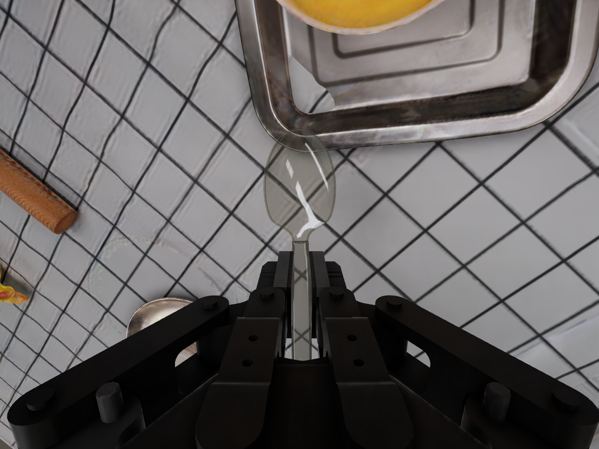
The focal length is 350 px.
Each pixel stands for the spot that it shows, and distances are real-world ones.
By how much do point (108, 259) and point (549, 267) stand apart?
36.4 cm

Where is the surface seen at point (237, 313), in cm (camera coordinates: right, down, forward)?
(-2.1, 3.0, 11.7)

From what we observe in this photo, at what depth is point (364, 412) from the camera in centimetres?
6.3

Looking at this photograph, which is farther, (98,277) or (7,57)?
(98,277)

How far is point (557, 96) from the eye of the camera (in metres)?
0.182

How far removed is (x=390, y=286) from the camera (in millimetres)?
266

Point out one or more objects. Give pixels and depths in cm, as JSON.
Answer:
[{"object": "yellow rubber chicken", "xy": [10, 295], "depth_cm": 35.4}, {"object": "brown wooden rolling pin", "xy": [26, 193], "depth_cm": 29.6}]

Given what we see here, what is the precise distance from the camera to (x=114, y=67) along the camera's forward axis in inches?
10.16

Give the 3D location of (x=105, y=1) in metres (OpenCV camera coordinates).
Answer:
(-0.134, -0.154, 0.239)

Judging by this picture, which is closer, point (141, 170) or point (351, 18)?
point (351, 18)

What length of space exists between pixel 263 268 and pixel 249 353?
68 millimetres

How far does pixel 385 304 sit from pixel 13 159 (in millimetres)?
363

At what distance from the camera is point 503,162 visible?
0.709 ft

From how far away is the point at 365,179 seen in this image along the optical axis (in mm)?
241

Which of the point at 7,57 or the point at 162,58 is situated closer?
the point at 162,58

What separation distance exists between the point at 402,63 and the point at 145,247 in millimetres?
256

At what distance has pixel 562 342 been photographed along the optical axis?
0.247 meters

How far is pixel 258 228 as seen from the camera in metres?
0.277
